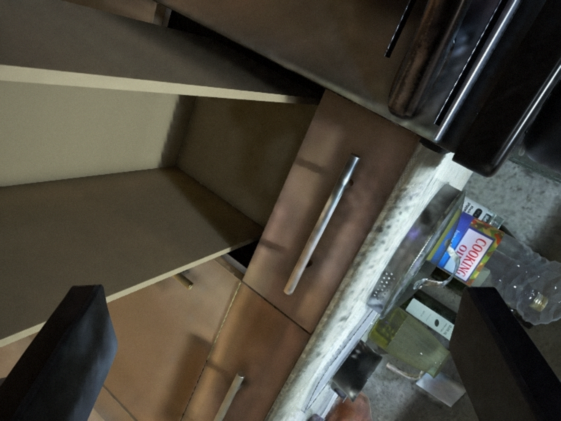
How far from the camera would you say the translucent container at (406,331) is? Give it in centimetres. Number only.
101.5

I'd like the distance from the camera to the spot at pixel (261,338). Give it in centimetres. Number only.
62.4

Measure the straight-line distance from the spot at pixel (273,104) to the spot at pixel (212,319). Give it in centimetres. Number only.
35.0

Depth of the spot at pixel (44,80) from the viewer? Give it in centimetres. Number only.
26.8

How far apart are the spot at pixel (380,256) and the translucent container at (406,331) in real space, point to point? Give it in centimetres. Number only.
61.2

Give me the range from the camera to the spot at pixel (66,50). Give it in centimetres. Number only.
31.7

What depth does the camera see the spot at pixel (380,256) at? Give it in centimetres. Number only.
48.3

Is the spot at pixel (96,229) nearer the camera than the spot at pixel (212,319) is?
Yes.

